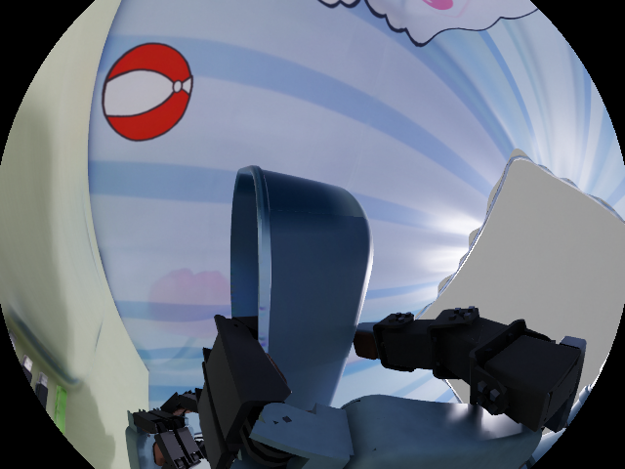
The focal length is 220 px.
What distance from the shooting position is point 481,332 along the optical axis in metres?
0.064

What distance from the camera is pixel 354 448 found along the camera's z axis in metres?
0.034

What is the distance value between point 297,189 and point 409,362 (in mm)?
108

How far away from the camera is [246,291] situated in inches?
9.57

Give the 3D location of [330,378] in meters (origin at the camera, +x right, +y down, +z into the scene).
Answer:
(0.012, 0.095, 0.124)

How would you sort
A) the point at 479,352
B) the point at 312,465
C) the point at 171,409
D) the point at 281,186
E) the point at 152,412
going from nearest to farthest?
the point at 312,465 → the point at 479,352 → the point at 281,186 → the point at 152,412 → the point at 171,409

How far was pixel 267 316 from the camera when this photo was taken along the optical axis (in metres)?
0.080

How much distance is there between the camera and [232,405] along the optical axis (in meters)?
0.043

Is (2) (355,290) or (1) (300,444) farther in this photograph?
(2) (355,290)

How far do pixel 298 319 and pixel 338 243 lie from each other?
0.124ft

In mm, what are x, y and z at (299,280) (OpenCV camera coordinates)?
(-5, 18, 86)

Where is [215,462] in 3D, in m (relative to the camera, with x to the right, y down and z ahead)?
(-0.031, 0.073, 0.038)

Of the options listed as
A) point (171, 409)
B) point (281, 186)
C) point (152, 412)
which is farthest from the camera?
point (171, 409)

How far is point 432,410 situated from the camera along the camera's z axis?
1.85 inches

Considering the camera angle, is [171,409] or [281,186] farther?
[171,409]

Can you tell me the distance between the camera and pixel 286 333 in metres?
0.089

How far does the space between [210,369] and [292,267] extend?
0.052 meters

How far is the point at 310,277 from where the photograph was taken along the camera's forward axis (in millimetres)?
89

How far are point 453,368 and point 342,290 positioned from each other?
0.229 ft

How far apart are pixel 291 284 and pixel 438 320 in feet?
0.233

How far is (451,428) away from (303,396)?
0.101m

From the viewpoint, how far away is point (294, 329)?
9.2 centimetres

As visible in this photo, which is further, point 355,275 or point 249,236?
point 249,236
